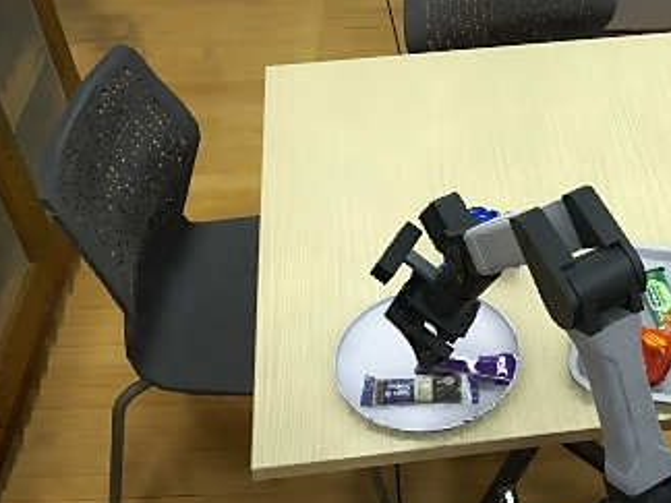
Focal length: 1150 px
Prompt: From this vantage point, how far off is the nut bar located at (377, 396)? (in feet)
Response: 5.3 ft

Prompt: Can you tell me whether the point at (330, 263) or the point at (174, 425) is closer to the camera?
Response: the point at (330, 263)

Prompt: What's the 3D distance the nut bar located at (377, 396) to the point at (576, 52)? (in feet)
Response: 2.9 ft

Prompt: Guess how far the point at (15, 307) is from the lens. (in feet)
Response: 8.3 ft

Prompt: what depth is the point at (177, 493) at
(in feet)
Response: 7.9 ft

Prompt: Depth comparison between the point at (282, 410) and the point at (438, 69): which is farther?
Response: the point at (438, 69)

